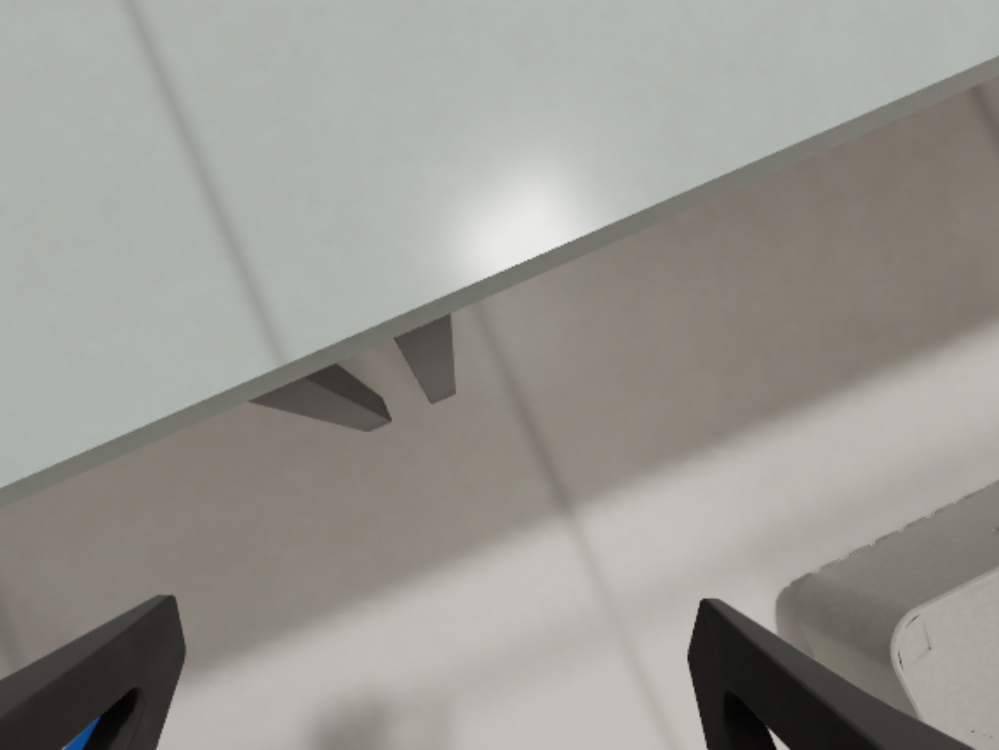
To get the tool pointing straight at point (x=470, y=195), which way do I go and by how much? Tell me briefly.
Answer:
0.01 m right and 0.06 m up.
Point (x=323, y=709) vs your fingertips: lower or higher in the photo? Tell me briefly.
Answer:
Point (x=323, y=709) is lower in the photo.
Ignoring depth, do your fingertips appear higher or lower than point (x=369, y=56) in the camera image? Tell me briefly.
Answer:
In the camera image, the fingertips appear lower than point (x=369, y=56).
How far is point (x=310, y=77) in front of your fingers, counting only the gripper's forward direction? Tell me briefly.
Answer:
0.12 m more.
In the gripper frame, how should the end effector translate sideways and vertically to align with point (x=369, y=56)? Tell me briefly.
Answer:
Move 0.02 m left and 0.10 m up.
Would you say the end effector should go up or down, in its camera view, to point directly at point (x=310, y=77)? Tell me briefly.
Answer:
Up, in the camera frame.
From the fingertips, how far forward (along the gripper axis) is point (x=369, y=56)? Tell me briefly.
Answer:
Close to 0.13 m.
